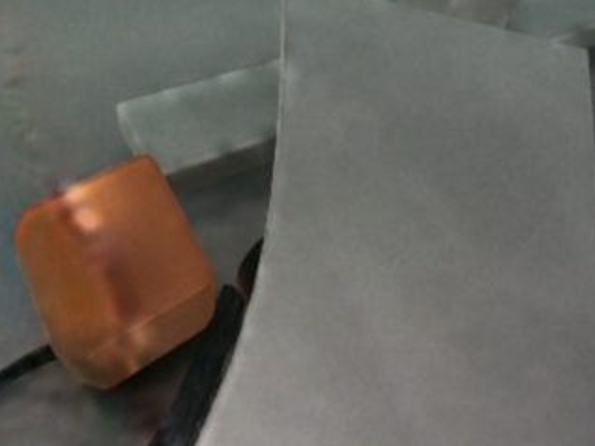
<question>Give me the width of the orange box, please.</question>
<answer>8.3 centimeters.</answer>
<question>Quick one: depth of the orange box?</question>
<answer>24.5 centimeters.</answer>
